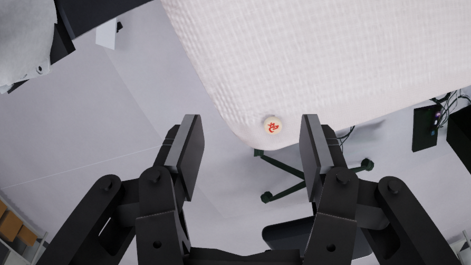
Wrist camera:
Along the tool axis, pixel (x=49, y=53) sits beyond the tool tip by 171 millimetres.
Ignoring sideways offset, pixel (x=19, y=22) is ahead of the fingertips along the gripper's axis by 120 millimetres.
The lateral shift required before the jaws line up with pixel (x=49, y=53) is 288 millimetres left.
From the hand's current position, pixel (x=19, y=22) is to the left.
